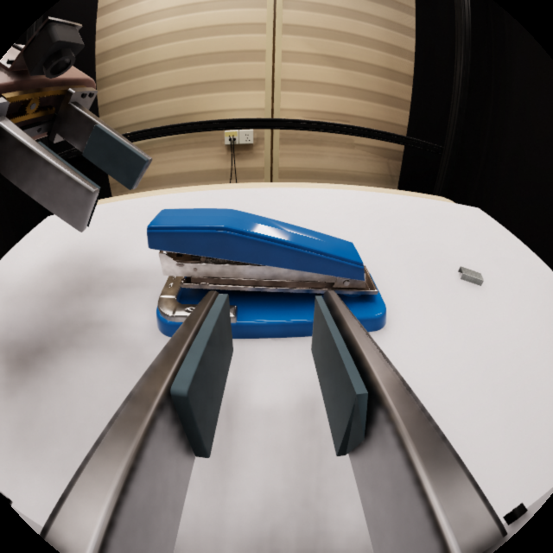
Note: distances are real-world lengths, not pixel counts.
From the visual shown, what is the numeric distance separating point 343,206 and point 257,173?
3.954 feet

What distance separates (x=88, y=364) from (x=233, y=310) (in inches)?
3.59

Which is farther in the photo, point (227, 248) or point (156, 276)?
point (156, 276)

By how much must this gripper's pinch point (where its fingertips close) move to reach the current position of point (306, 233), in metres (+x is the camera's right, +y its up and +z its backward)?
(0.017, 0.037, -0.044)

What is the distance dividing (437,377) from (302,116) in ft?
4.617

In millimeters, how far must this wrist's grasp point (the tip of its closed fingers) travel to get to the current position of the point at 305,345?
51

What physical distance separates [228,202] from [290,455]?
0.257 metres

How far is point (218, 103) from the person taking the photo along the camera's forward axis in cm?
105.0

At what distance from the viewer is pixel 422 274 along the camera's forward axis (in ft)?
0.560

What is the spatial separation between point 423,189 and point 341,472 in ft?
5.133

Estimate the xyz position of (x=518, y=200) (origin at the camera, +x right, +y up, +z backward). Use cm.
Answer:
(114.9, 36.0, -69.8)

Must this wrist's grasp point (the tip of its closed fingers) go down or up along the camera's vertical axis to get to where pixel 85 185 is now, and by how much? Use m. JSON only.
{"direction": "up", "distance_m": 0.050}

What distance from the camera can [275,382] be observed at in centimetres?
10.4

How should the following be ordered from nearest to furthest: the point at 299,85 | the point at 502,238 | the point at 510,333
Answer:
the point at 510,333, the point at 502,238, the point at 299,85

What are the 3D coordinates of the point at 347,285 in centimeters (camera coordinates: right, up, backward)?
(3.9, -0.5, -12.7)

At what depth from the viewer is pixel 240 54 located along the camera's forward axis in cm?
88.1

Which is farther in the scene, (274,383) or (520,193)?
(520,193)

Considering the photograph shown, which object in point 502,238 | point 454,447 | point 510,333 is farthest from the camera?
point 502,238

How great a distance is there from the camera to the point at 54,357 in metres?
0.098

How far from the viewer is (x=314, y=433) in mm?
84

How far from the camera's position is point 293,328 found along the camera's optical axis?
12.2 cm

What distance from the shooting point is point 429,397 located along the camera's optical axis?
3.64 inches

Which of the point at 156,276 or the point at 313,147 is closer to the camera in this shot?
the point at 156,276

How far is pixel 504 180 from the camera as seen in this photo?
0.739 metres

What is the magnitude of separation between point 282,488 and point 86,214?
0.427ft

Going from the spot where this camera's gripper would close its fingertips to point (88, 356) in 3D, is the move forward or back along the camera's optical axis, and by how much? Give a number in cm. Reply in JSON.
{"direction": "forward", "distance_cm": 2.7}

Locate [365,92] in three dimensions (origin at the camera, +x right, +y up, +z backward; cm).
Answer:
(51.6, 106.4, -104.5)
